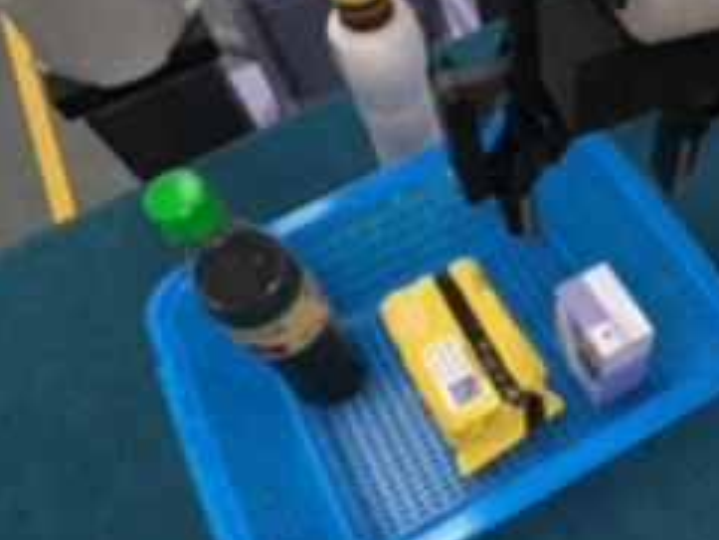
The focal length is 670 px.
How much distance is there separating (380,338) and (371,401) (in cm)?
5.5

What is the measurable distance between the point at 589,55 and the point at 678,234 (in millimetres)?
313

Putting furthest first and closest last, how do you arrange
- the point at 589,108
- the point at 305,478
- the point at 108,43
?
the point at 108,43
the point at 305,478
the point at 589,108

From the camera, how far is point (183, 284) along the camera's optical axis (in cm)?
51.6

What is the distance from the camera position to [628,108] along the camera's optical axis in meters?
0.171

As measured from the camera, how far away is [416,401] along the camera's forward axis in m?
0.525

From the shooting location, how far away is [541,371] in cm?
46.0

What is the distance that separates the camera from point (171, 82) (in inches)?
31.49

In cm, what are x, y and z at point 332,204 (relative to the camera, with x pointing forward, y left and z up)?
(51.6, 1.4, 4.6)

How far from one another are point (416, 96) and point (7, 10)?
1.447ft

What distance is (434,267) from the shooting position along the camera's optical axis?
1.894ft

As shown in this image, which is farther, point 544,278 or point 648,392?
point 544,278

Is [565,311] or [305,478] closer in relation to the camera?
[565,311]

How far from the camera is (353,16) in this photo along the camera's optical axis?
0.469 meters

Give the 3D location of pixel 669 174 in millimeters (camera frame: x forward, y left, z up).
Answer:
(312, -152, 48)

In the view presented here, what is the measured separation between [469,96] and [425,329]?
27.0 cm

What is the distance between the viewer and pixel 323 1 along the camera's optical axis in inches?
32.56
